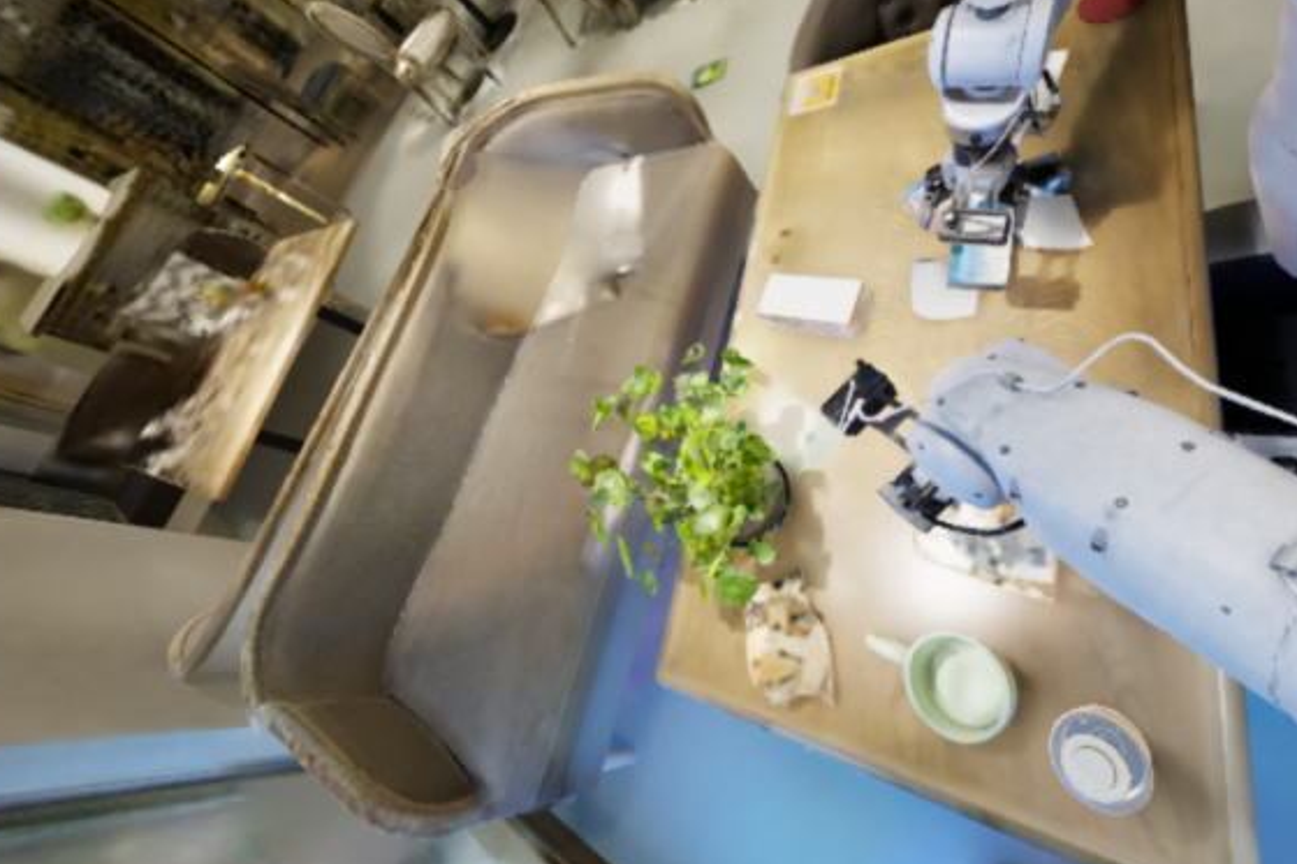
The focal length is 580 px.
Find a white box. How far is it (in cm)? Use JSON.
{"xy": [832, 309], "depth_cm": 89.1}
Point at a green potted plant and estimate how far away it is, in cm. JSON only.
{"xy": [739, 508], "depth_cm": 65.9}
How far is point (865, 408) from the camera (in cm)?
55.5
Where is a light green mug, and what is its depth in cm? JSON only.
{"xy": [960, 693], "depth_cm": 65.3}
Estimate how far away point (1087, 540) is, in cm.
27.1
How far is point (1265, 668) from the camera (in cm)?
21.2
